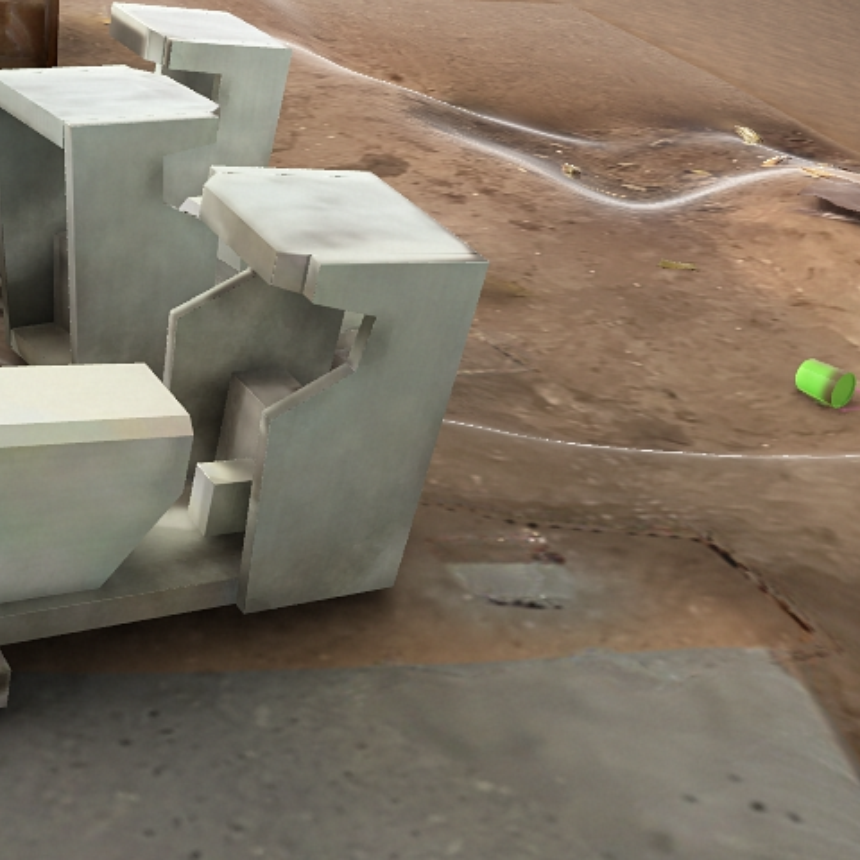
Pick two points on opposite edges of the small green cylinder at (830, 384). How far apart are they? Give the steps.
Actual size ≈ 4.2 cm
Edges: (799, 368), (852, 395)
Size in pixels = √((852 - 799)² + (395 - 368)²) = 59 px
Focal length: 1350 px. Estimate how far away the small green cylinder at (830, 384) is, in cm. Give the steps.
Distance = focal length · actual size / size in pixels = 1350 · 4.2 / 59 = 96.1 cm
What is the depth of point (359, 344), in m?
0.54
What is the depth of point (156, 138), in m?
0.70
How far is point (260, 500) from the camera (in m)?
0.55
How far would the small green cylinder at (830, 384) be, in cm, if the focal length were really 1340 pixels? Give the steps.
Distance = focal length · actual size / size in pixels = 1340 · 4.2 / 59 = 95.4 cm
